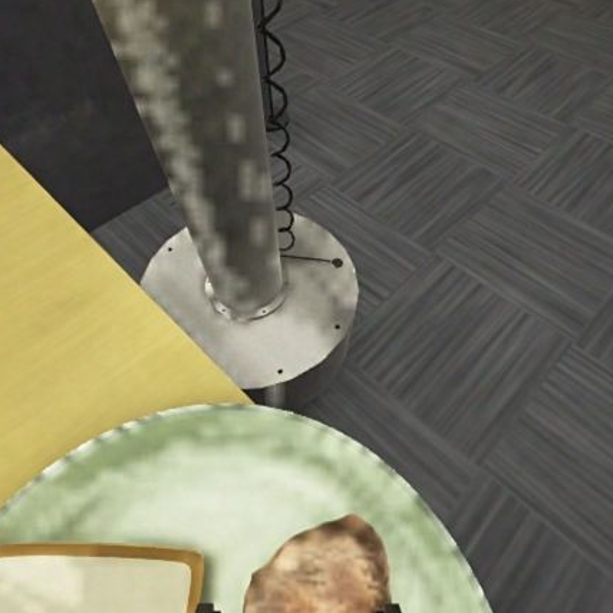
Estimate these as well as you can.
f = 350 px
From the camera's point of view, is point (609, 597) more than 40 centimetres away? (yes/no)
yes
What's the z-distance of point (365, 574) from the camera? In cm, please. Round it. Don't use digits.
nine centimetres
Relative to point (132, 547), how far back does point (438, 115) sit? In cm, please. Round it. Don't use digits.
one hundred fifty-five centimetres
Nearer to camera: point (144, 244), or point (181, 541)?
point (181, 541)
Point (187, 447) is how far from the camera? In cm, please. Round it. Don't use digits.
sixteen centimetres
For the log: distance between point (181, 541) and point (365, 574)? In cm, please. Round it. Don't use digits.
ten centimetres
